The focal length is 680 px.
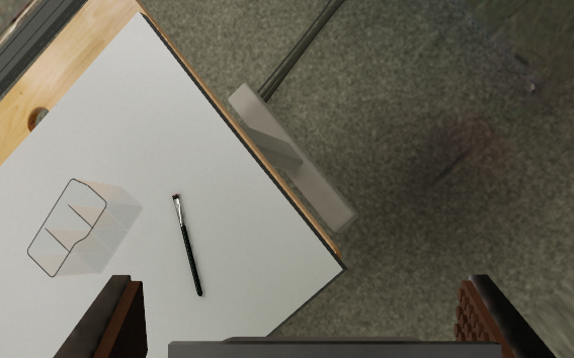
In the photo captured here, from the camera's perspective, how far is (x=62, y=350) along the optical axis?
0.130 meters

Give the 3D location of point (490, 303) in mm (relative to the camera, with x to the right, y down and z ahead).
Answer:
(45, 28, 149)

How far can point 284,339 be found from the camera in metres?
0.069

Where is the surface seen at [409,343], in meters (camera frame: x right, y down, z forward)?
(0.010, 0.013, 0.055)

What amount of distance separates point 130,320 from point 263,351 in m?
0.101

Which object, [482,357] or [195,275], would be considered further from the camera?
[195,275]

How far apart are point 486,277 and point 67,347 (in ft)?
0.314

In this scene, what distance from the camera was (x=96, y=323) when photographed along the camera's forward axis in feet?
0.460

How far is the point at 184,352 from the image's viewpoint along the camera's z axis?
2.14 inches

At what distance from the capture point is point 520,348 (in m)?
0.131

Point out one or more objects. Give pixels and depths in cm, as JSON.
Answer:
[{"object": "makeup brush", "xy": [177, 205], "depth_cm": 95.2}]

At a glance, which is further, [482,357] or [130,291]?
[130,291]

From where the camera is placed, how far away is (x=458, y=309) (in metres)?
0.161

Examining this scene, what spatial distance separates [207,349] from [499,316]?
104mm

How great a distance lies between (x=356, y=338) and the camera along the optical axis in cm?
7.0

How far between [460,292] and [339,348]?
11.2 centimetres

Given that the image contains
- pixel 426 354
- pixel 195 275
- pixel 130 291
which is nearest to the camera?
pixel 426 354

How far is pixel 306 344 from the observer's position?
0.055 m
